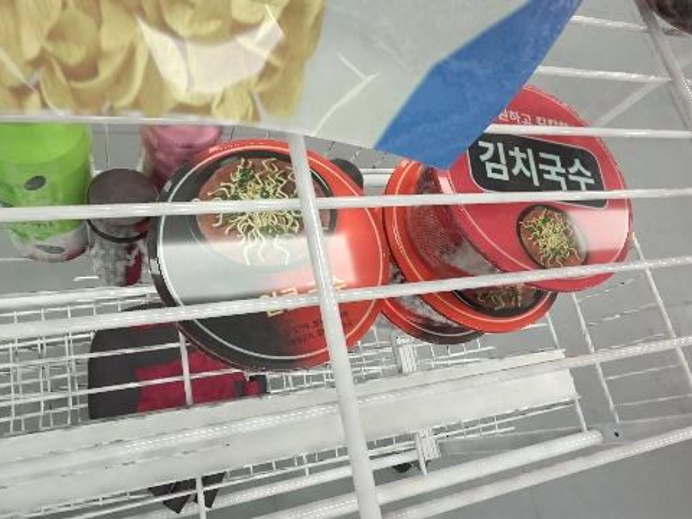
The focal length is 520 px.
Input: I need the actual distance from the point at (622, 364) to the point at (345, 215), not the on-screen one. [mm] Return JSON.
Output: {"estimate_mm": 923}
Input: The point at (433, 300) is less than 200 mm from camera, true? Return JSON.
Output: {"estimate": false}
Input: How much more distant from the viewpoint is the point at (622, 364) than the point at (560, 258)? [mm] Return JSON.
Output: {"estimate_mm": 776}
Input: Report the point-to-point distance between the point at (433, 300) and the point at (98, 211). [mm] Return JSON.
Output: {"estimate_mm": 212}
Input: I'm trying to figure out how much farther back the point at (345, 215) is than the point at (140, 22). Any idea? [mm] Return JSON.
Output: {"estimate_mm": 199}
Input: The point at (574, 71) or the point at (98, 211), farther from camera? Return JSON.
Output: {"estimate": "point at (574, 71)"}
